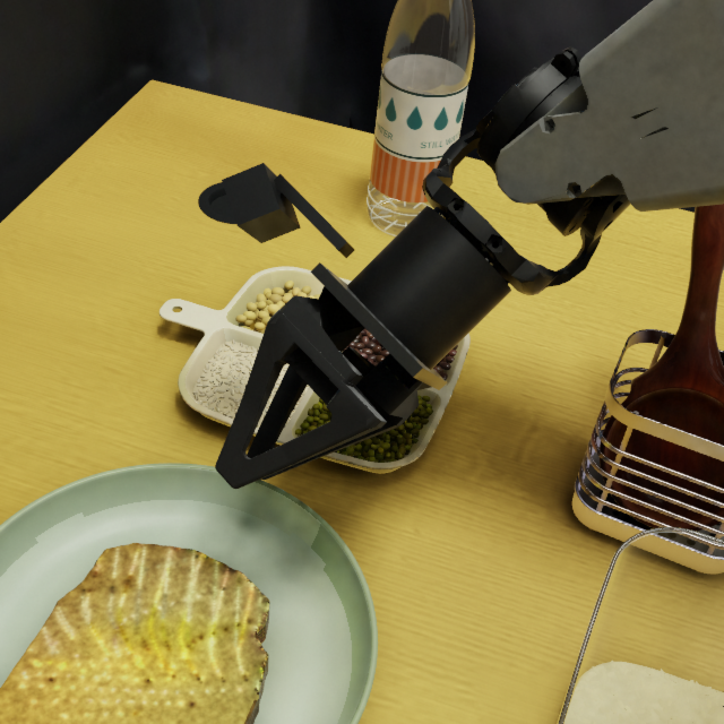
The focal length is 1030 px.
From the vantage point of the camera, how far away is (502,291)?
0.477 meters

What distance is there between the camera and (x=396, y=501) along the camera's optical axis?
1.982ft

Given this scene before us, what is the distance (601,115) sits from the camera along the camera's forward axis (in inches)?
16.56

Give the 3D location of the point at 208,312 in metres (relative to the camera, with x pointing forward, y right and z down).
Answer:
(0.683, -0.102, -0.033)

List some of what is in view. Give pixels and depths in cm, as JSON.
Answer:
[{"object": "silver wire basket", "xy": [617, 524], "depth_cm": 58.2}, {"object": "clear box", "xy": [680, 634], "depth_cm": 49.3}]

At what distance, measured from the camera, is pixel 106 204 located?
79.7 cm

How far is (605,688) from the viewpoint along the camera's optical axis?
509mm

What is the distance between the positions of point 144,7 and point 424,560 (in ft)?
1.938

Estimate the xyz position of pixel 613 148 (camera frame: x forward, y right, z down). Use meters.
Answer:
(0.423, 0.103, -0.087)

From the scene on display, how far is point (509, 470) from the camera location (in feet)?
2.069

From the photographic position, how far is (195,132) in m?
0.885

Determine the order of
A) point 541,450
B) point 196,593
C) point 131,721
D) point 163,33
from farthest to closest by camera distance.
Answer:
1. point 163,33
2. point 541,450
3. point 196,593
4. point 131,721

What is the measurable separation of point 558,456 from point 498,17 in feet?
2.366

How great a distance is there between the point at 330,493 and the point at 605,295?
28.8cm

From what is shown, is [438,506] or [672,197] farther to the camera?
[438,506]

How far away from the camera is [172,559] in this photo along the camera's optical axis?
529 millimetres

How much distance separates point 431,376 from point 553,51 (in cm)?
83.4

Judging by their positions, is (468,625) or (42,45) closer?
(468,625)
